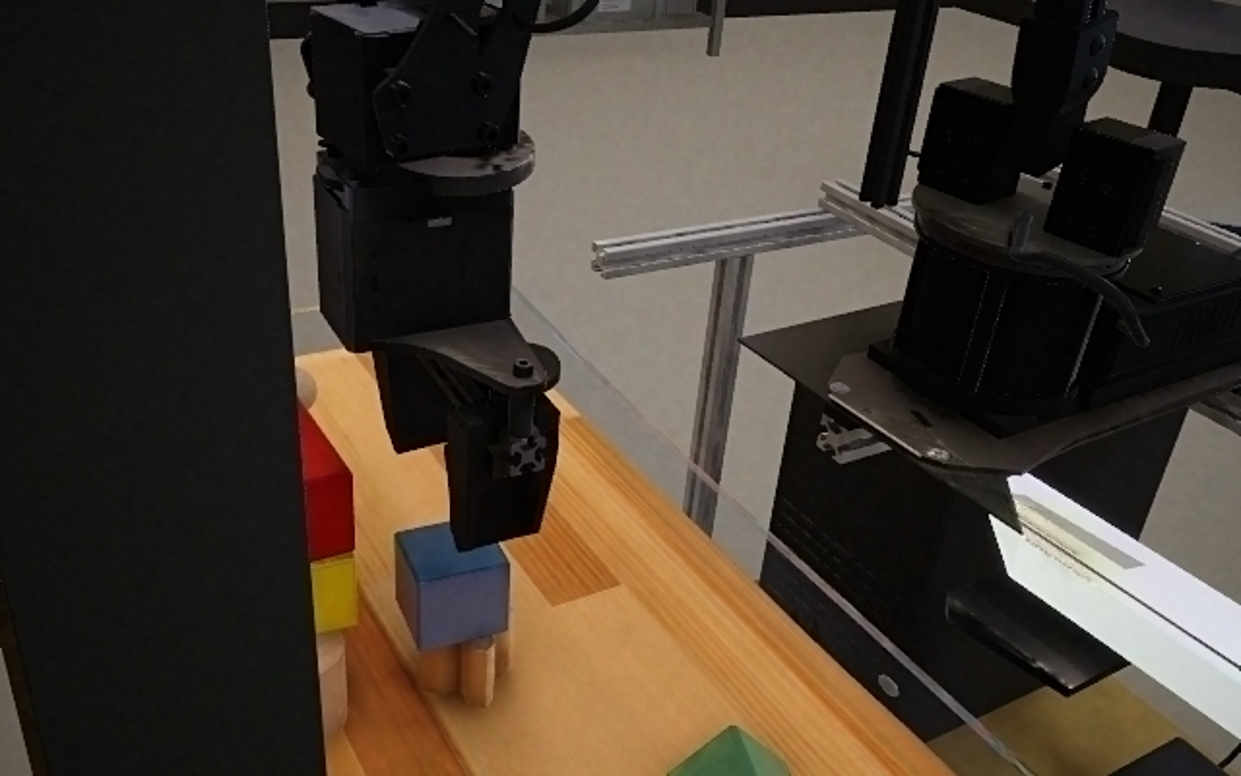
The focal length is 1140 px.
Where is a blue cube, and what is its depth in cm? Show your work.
Position in the image: (445, 581)
Endpoints: (440, 524), (466, 642)
Size in the image = √((466 - 440)² + (642 - 524)²) = 121 px
Actual size ≈ 3.9 cm
Depth = focal length · actual size / size in the image = 1140 · 3.9 / 121 = 36.7 cm
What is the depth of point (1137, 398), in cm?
55.6
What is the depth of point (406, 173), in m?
0.287
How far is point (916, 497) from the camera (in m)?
0.753
